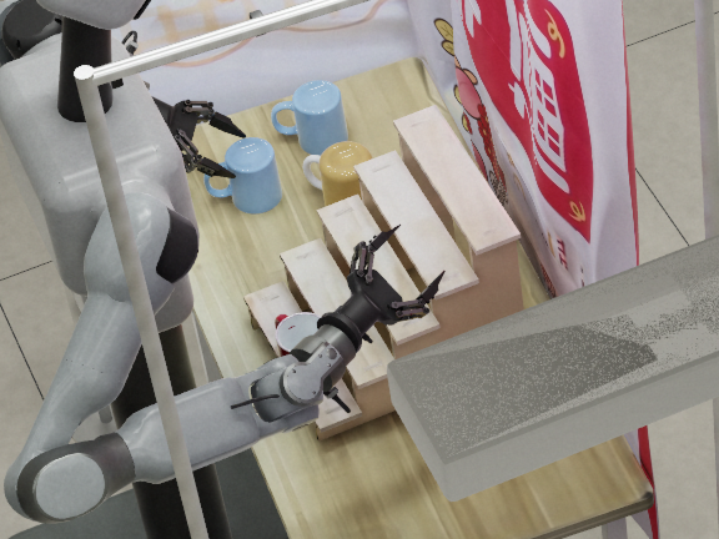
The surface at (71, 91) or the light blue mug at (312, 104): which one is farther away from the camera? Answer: light blue mug at (312, 104)
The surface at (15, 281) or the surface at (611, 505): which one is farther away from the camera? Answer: surface at (15, 281)
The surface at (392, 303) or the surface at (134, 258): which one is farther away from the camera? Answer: surface at (392, 303)
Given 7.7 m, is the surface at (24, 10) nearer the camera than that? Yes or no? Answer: yes
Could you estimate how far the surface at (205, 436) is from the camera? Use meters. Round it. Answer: 4.0
